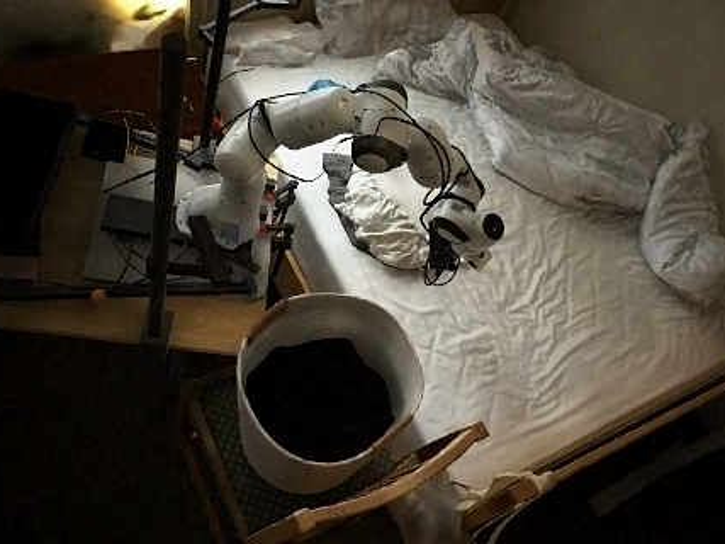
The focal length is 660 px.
Operator: What's the camera's distance to the spot at x=569, y=368? Use m. Number only.
Robot: 2.10
Operator: Distance of the white basket near x=321, y=310 from the lens? Use m. Number only.
Robot: 1.62
Operator: How far would I have to move to get from the white basket near x=321, y=310 to the crumpled duvet near x=576, y=121 in a straight line? Use m. Number only.
Robot: 1.44
Operator: What's the depth to the spot at x=367, y=43? Use m. Number only.
Robot: 2.60
Operator: From the camera, how far is the crumpled duvet near x=576, y=121? Use m. Number only.
Robot: 2.51
Operator: Say how much deeper the dark gray shirt near x=343, y=172 sits than the spot at x=403, y=97. Use m. Number only.
Robot: 0.77
Operator: How far is the spot at x=389, y=410 from the dark gray shirt near x=343, y=172? Use m. Number only.
Robot: 0.91
Operator: What's the distance between the spot at x=518, y=243 and the spot at x=403, y=97? Use m. Number only.
Robot: 1.03
